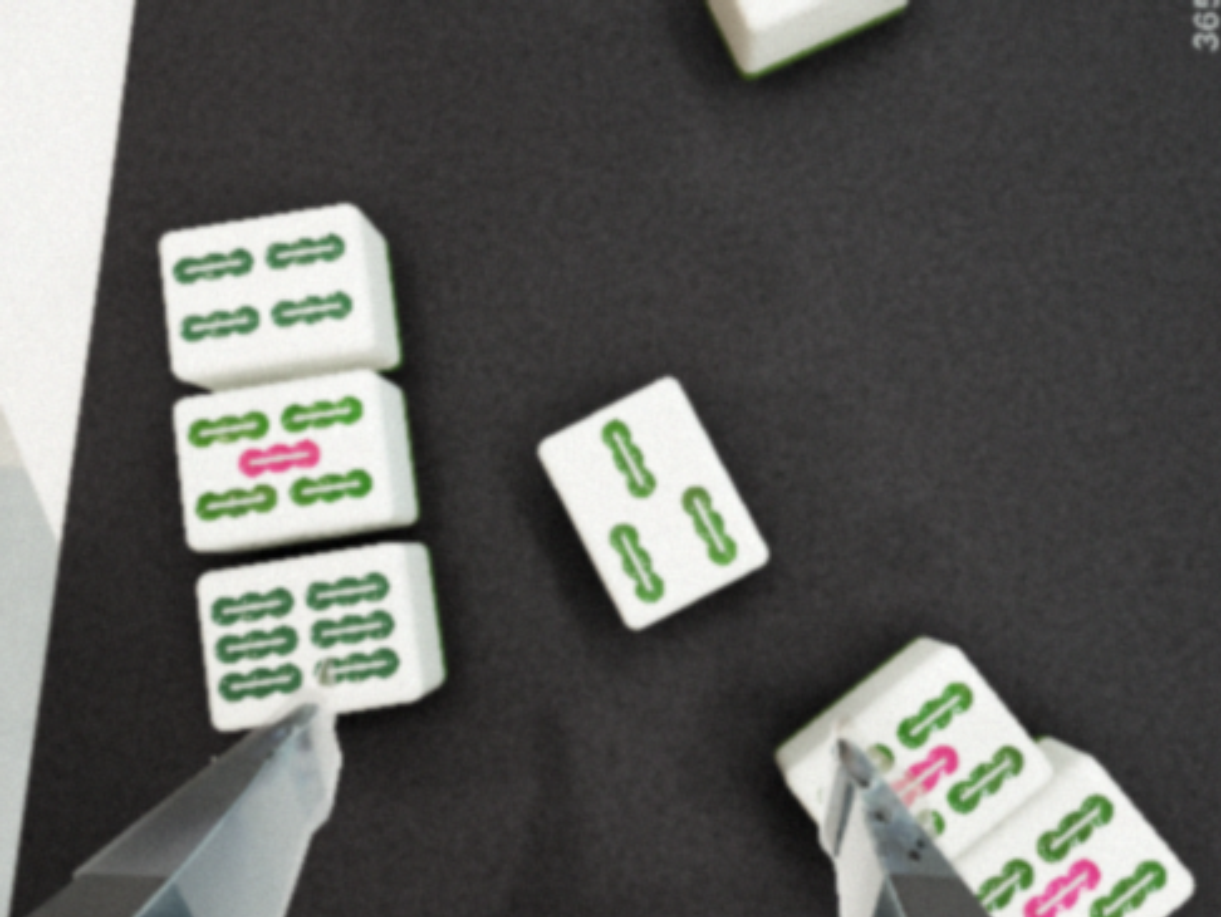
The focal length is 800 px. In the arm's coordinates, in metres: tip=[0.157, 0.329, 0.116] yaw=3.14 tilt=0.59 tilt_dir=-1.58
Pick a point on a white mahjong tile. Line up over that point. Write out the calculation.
White mahjong tile: at (330, 285)
Going straight down, the gripper lands at: (620, 668)
Error right in the image ≈ -0.065 m
Error up in the image ≈ 0.080 m
Image right, in the arm's axes = (cos(yaw), sin(yaw)) = (cos(3.14), sin(3.14)) = (-1.000, 0.002)
Image up, in the arm's axes = (-sin(yaw), cos(yaw)) = (-0.002, -1.000)
Move = error right × image right + error up × image up = -0.065 × (-1.000, 0.002) + 0.080 × (-0.002, -1.000) = (0.065, -0.080) m
Target = tip + move = (0.157, 0.329) + (0.065, -0.080) = (0.222, 0.249) m
Distance to move = √(0.065² + (-0.080)²) = 0.103 m
Lined up before moving (within 0.02 m)? 0.103 ≥ 0.02, so no
